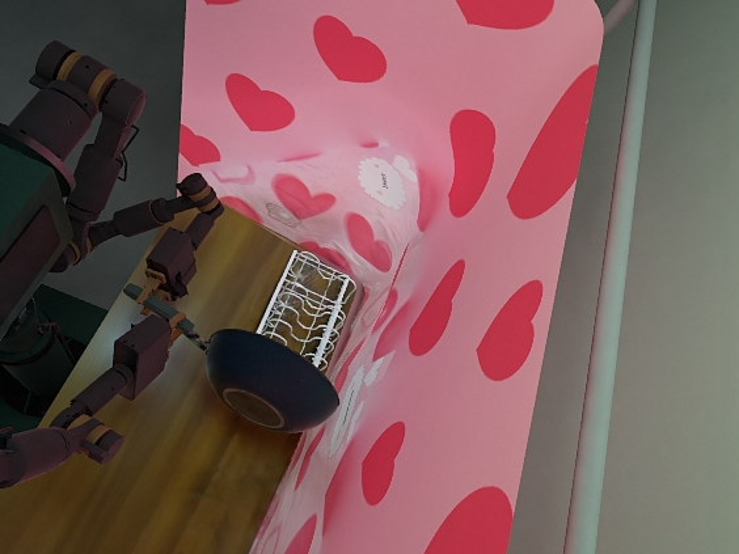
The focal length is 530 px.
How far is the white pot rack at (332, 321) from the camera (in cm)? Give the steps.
Real size ≈ 21.0 cm
Edge pixels: (273, 292), (343, 324)
Size in pixels = sqrt((343 - 273)^2 + (324 - 292)^2) = 77 px
Distance from the camera = focal length * real size / size in pixels = 530 * 21.0 / 77 = 144.5 cm
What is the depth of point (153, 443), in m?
1.215
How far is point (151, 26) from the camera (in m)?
2.388
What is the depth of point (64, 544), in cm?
109.1
